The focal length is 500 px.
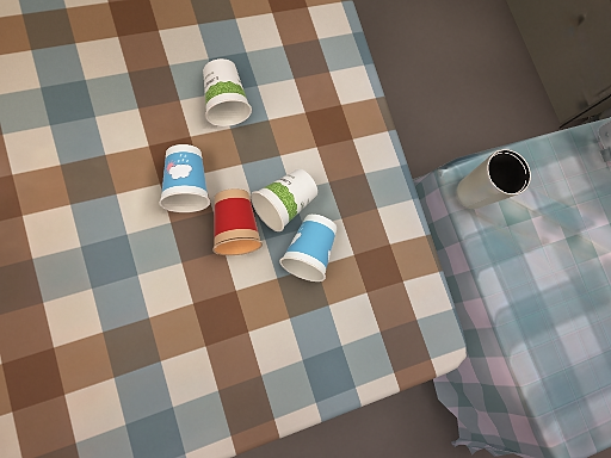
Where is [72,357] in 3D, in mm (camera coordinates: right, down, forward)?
(-316, 174, 679)

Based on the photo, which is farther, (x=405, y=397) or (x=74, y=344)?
(x=405, y=397)

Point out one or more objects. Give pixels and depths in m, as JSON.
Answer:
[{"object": "white green paper cup", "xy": [229, 107], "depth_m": 0.806}, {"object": "red paper cup", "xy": [234, 216], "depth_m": 0.707}, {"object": "blue white paper cup", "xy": [320, 230], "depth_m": 0.733}, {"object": "beige tumbler", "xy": [497, 179], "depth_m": 0.916}]

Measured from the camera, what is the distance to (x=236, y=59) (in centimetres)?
83.1

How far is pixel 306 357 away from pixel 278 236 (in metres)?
0.186

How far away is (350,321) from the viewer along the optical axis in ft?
2.519

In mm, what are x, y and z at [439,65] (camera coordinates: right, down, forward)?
(386, -472, 1445)

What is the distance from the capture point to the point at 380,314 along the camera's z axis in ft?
2.559

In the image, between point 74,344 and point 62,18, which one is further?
point 62,18

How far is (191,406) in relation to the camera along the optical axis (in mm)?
695

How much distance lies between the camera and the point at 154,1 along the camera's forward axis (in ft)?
2.708

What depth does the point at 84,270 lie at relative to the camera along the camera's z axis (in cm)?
70.8

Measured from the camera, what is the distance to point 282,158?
807mm

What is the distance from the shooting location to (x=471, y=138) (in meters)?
1.409

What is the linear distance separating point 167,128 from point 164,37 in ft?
0.519

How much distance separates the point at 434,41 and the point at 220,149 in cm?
94.3

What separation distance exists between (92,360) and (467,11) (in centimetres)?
140.8

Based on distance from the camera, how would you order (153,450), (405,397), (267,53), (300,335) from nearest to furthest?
(153,450)
(300,335)
(267,53)
(405,397)
